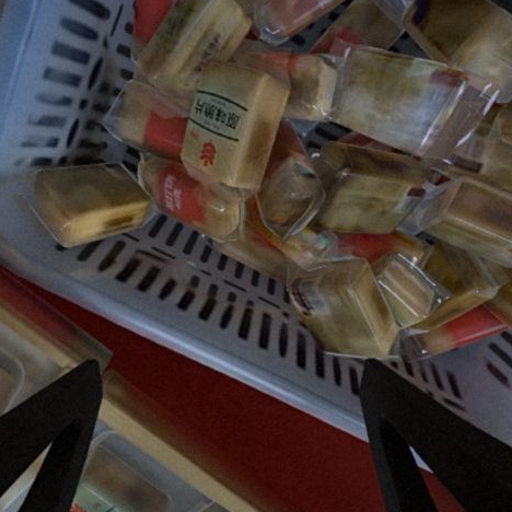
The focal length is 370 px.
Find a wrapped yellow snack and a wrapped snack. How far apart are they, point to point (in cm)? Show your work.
Wrapped yellow snack: at (171, 92), depth: about 23.4 cm
Wrapped snack: at (231, 128), depth: about 21.4 cm
Gap across the image: about 4.7 cm
Depth gap = 23.4 - 21.4 = 2.0 cm
Total distance = sqrt(gap across the image^2 + depth gap^2) = sqrt(4.7^2 + 2.0^2) = 5.1 cm
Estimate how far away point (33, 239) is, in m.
0.238
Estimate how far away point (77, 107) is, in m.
0.245
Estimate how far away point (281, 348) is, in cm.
25.6
